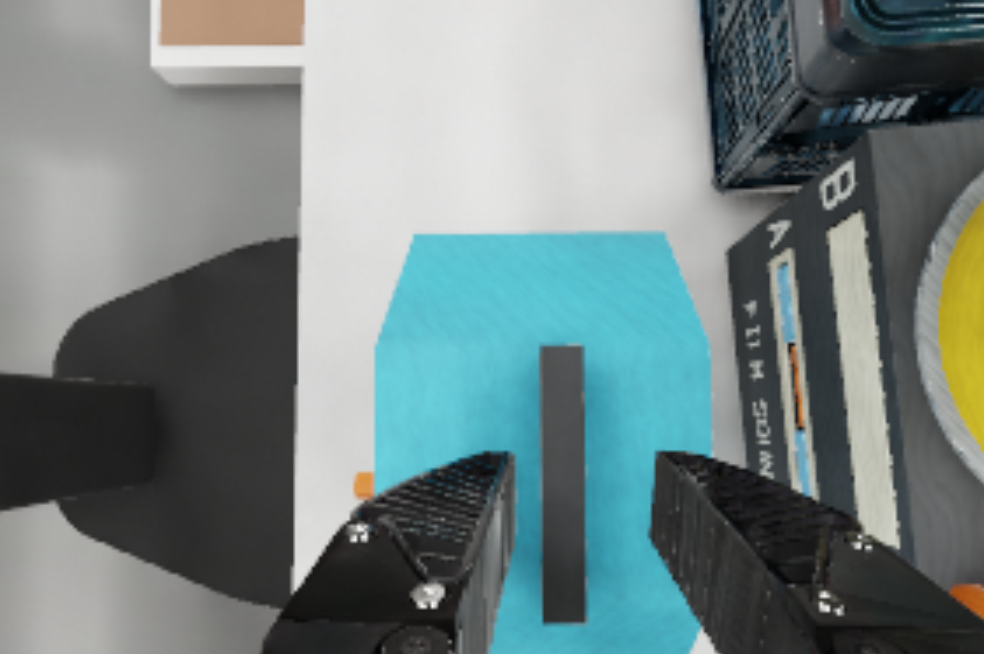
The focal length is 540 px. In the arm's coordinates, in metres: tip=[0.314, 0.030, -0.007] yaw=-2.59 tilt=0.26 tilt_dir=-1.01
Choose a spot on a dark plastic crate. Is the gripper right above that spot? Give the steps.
Dark plastic crate: at (803, 5)
Where the gripper would land: (581, 493)
Error right in the image ≈ 0.109 m
Error up in the image ≈ 0.206 m
Image right, in the arm's axes = (cos(yaw), sin(yaw)) = (cos(-2.59), sin(-2.59)) = (-0.852, -0.524)
Image up, in the arm's axes = (-sin(yaw), cos(yaw)) = (0.524, -0.852)
Move = error right × image right + error up × image up = 0.109 × (-0.852, -0.524) + 0.206 × (0.524, -0.852) = (0.015, -0.233) m
Target = tip + move = (0.314, 0.030) + (0.015, -0.233) = (0.329, -0.203) m
Length of the move = √(0.015² + (-0.233)²) = 0.233 m
Lined up (within 0.02 m)? 0.233 ≥ 0.02, so no
